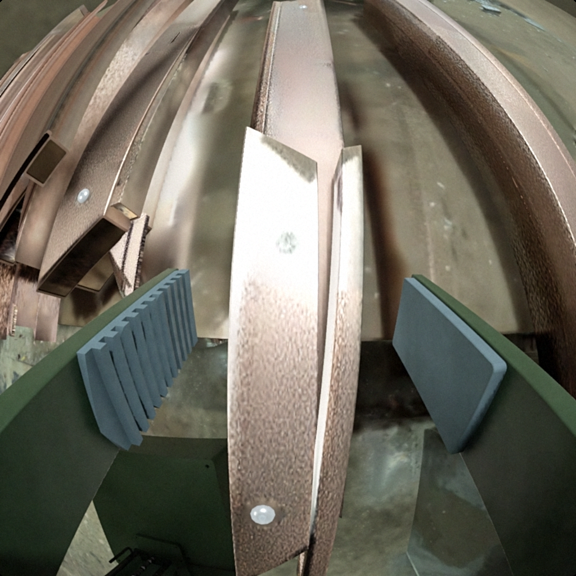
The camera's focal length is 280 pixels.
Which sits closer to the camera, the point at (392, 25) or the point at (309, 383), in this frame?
point at (309, 383)

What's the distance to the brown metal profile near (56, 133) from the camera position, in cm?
8.6

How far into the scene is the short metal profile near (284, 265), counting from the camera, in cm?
9.2

